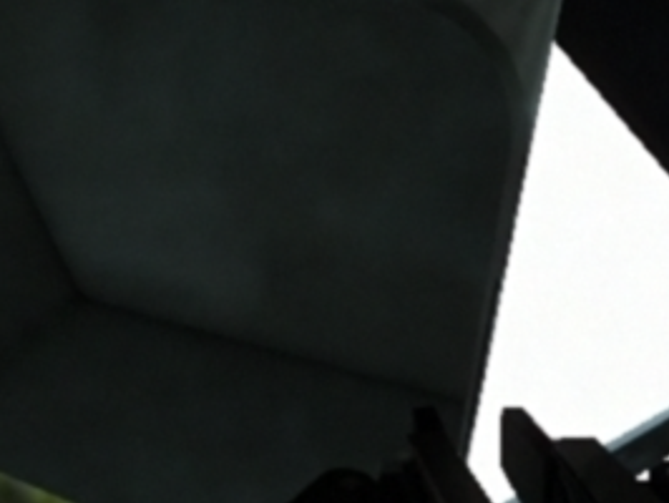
- Along the gripper frame's vertical axis, how far is pixel column 471, row 162 from where the gripper points, in centimeters?
= up by 9.5
- Along the gripper frame's vertical axis, how far is pixel column 358, row 162 from where the gripper points, in centimeters?
= up by 9.7
- Lateral offset direction of pixel column 358, row 162 relative to the TCP: left or right?
= left
- How far apart are the jaw tips and pixel column 305, row 426, in centimeters? Digits only.
= 20.4
- Align with pixel column 471, row 162: left or right?
= right
- What depth does the camera see pixel column 471, row 162 at, in centimeters? Digits only.
= 24.9
- From the tips of the fingers, how far forward along the approach axis is pixel column 358, row 162, in centimeters? Digits only.
= 13.1
